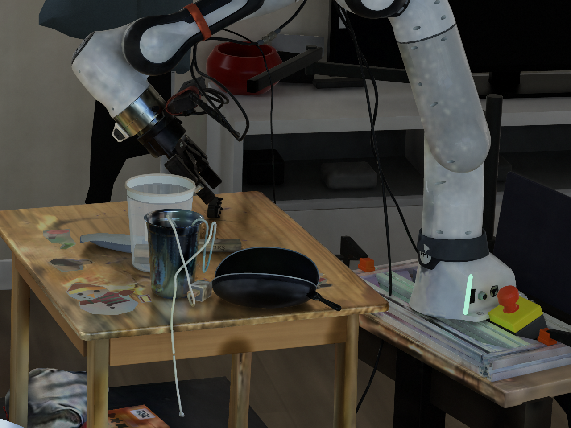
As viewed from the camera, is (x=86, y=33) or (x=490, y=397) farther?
(x=86, y=33)

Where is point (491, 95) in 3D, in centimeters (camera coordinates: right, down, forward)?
(39.9, -22.9, 449.6)

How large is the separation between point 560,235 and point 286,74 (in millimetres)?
667

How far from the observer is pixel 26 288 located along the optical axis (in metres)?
3.994

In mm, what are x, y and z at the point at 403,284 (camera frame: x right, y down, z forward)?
(223, 134, 4397)

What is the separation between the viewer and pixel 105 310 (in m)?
3.575

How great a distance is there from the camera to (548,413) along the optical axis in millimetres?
4060

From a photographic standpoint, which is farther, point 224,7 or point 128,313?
point 224,7

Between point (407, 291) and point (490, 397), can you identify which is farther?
point (407, 291)

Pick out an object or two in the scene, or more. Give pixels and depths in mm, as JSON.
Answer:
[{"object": "black round container", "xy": [279, 282], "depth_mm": 3575}, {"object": "black toy vehicle", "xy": [213, 212], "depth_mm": 4018}]

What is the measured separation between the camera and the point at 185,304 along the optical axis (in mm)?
3613

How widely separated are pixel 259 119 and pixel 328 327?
2340 mm

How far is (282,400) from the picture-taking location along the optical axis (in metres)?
5.698

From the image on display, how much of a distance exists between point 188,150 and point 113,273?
374 millimetres

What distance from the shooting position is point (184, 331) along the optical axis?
358.5cm

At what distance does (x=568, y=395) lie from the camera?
13.432 feet

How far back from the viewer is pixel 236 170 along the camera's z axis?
5984mm

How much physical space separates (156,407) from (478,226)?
0.810 meters
